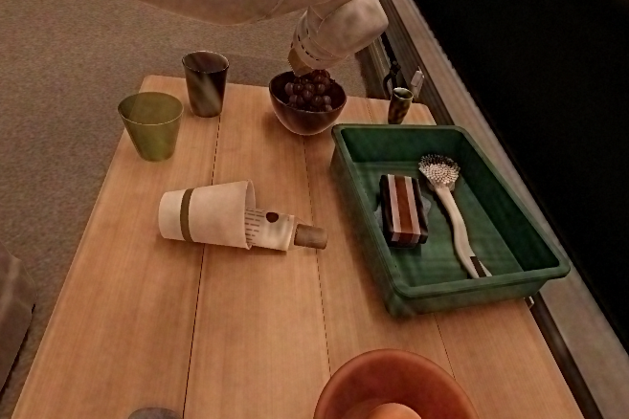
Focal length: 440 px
Tip to tip, the dark cup located at 199,82 measures about 11.7 centimeters.
The true length of the white cup located at 198,208, not its pixel size, is 10.8 centimeters.
The dark cup located at 199,82 is approximately 6.4 centimeters in width.
Comparing the dark cup located at 199,82 with the white cup located at 198,208, the object at greater depth is the dark cup.
